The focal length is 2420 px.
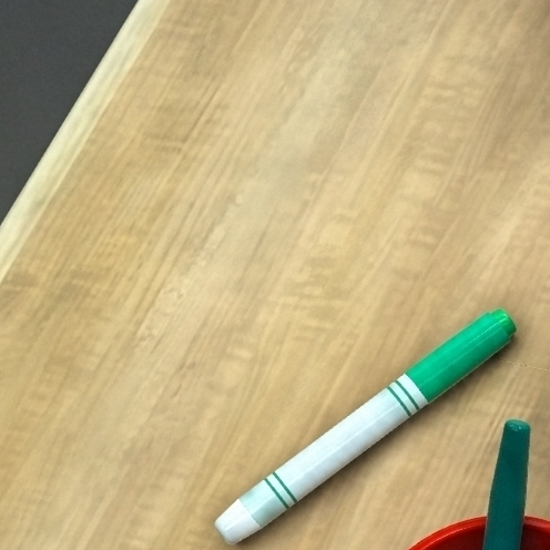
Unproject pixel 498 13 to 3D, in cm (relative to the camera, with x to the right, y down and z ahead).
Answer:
(9.6, -11.2, 103.8)

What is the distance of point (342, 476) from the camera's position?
925 millimetres

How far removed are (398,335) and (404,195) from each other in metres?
0.070

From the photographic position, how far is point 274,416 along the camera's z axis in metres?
0.954

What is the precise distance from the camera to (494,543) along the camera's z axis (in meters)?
0.778

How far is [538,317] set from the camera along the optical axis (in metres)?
0.937

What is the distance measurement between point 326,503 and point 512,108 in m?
0.194

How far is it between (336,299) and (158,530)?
12.0 centimetres

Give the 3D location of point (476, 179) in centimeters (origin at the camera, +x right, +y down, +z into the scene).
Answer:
(8.2, -3.9, 98.9)

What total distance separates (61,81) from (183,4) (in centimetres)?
149.0

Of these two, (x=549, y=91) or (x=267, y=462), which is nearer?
(x=267, y=462)

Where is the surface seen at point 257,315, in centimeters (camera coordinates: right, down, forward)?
(-0.7, 1.7, 98.7)

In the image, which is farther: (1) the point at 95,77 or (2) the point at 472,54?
(1) the point at 95,77

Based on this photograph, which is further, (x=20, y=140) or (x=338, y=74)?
(x=20, y=140)

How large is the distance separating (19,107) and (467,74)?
63.25 inches

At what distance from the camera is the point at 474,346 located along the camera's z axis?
92.2 centimetres

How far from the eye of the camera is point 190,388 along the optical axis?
977mm

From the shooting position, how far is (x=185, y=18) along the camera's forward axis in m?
1.106

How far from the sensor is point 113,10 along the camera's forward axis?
262.5 centimetres

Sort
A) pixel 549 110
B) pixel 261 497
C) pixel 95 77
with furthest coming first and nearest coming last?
pixel 95 77, pixel 549 110, pixel 261 497

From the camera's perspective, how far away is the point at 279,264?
3.277 ft

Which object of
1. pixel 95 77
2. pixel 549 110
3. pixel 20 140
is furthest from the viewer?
pixel 20 140

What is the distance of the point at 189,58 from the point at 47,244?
11.0 cm
